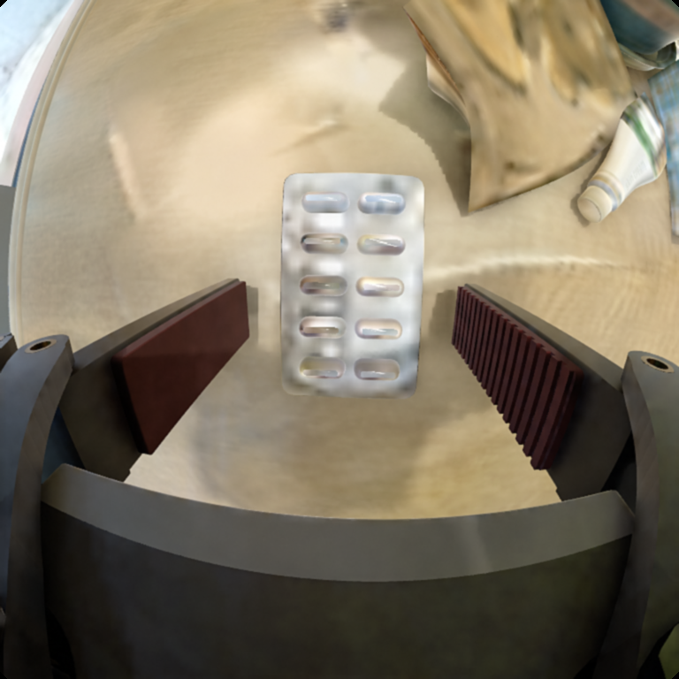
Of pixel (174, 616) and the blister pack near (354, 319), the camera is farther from the blister pack near (354, 319).
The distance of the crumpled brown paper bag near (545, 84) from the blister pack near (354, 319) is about six inches.
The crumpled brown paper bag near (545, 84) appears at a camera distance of four inches.
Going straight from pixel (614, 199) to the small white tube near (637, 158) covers two inches.
